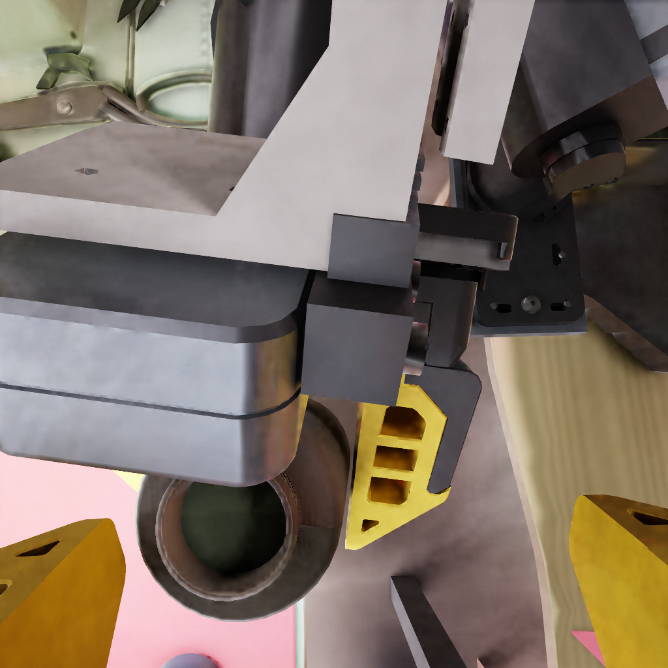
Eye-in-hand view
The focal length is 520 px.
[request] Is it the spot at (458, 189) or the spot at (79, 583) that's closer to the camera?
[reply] The spot at (79, 583)
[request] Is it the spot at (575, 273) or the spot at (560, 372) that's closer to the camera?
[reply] The spot at (575, 273)
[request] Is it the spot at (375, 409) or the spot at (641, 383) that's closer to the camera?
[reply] The spot at (375, 409)
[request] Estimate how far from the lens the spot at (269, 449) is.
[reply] ~6.3 cm
